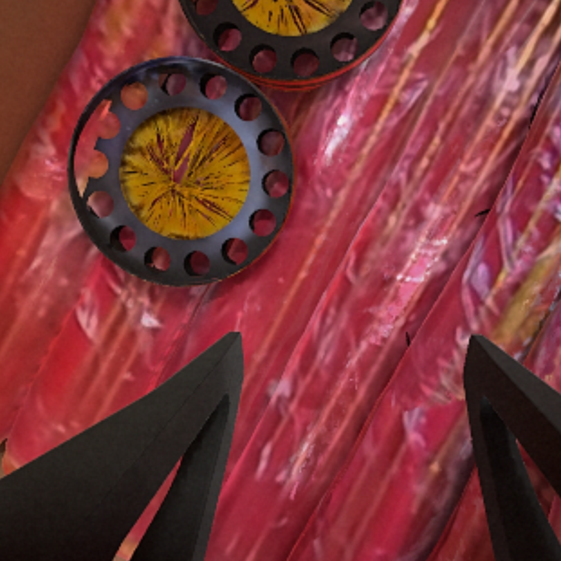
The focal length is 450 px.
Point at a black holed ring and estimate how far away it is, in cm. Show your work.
Pixel: (177, 278)
Endpoints: (99, 89), (264, 254)
Apparent size = sqrt((264 - 99)^2 + (254 - 89)^2) = 233 px
Actual size: about 16.9 cm
Distance from the camera = focal length * actual size / apparent size = 450 * 16.9 / 233 = 32.6 cm
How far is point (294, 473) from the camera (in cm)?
34.7
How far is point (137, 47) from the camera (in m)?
0.34
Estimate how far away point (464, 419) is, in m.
0.28
